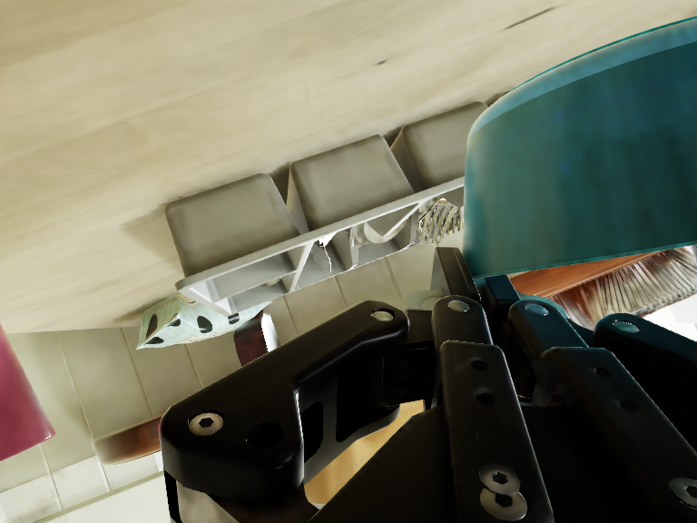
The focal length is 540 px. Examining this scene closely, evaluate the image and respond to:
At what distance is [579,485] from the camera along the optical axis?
8.0cm

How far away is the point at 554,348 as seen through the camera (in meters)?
0.103

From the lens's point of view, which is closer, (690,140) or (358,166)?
(690,140)

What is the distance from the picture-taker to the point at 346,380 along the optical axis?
0.420 ft

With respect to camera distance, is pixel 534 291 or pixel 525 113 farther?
pixel 534 291

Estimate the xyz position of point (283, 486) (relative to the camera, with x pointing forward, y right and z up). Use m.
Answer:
(0.081, -0.010, -0.034)

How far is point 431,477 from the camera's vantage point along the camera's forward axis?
3.15 inches

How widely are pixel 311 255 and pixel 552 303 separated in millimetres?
434

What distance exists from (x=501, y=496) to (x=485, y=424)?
1.3 cm

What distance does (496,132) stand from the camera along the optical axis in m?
0.141

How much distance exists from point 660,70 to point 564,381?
0.069m

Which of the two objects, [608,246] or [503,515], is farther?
[608,246]

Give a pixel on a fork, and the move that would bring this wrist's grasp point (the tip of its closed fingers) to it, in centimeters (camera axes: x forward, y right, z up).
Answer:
(444,213), offset (29.7, 4.7, 4.6)

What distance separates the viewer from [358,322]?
11.6 centimetres

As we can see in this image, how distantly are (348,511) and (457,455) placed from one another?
0.017 m

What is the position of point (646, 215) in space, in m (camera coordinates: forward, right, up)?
(0.109, 0.060, 0.009)

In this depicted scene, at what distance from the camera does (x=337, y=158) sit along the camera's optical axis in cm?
28.3

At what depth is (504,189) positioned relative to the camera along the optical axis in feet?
0.446
